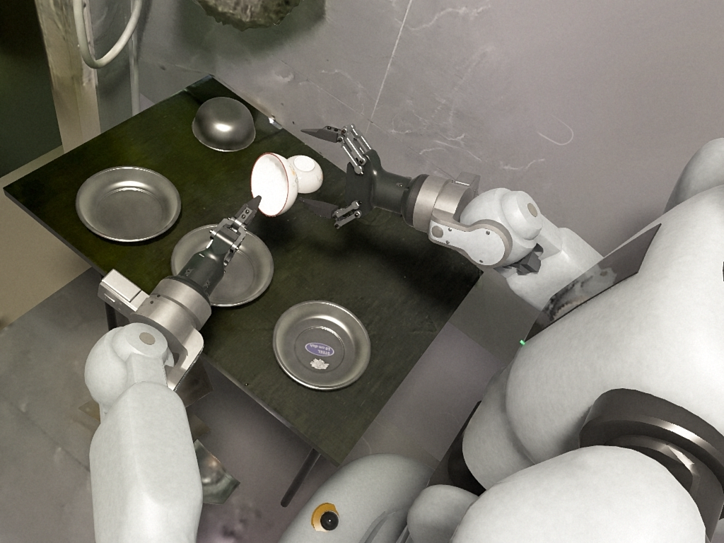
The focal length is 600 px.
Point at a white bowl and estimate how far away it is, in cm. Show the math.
Pixel: (271, 174)
Opposite edges: (275, 153), (275, 216)
Size in the image = 216 - 153 = 63 px
Actual size: about 8.5 cm
Distance from the camera = focal length * actual size / size in the image = 600 * 8.5 / 63 = 81.0 cm
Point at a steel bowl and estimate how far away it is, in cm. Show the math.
Pixel: (220, 127)
Opposite edges: (197, 111), (253, 139)
Size in the image = sqrt((253 - 197)^2 + (139 - 111)^2) = 63 px
Actual size: about 12.0 cm
Distance from the camera = focal length * actual size / size in the image = 600 * 12.0 / 63 = 114.3 cm
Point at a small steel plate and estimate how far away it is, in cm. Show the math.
Pixel: (335, 335)
Opposite edges: (276, 322), (366, 367)
Size in the image = sqrt((366 - 276)^2 + (367 - 322)^2) = 101 px
Actual size: about 16.2 cm
Distance from the camera = focal length * actual size / size in the image = 600 * 16.2 / 101 = 96.2 cm
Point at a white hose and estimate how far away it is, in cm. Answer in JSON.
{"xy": [109, 57], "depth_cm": 125.1}
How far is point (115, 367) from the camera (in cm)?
65.7
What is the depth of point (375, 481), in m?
1.381
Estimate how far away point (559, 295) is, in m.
0.584
